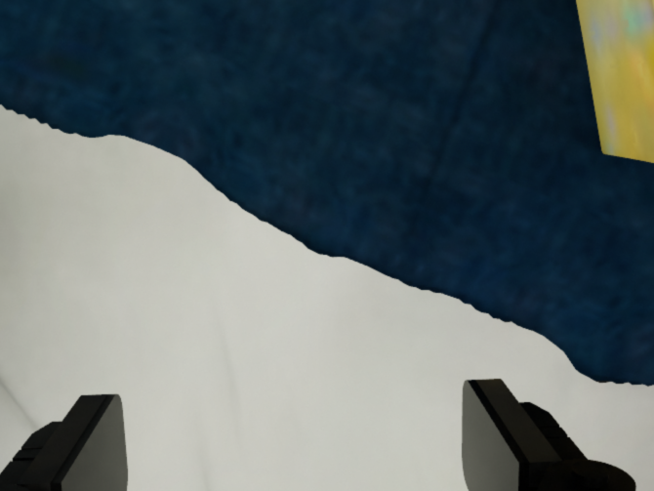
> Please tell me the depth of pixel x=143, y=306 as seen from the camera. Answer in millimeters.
283 mm.
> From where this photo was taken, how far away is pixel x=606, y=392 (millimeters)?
281 mm.
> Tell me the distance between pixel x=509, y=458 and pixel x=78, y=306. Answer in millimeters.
206 mm.
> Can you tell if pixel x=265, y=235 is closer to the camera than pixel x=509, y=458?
No.
